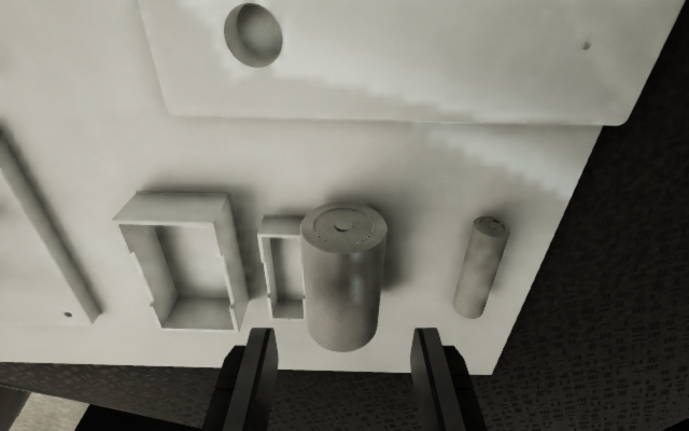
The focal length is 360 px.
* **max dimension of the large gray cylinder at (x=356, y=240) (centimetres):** 6.5
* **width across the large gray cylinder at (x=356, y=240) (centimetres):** 3.1
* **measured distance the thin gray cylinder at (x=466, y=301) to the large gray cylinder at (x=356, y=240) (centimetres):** 7.0
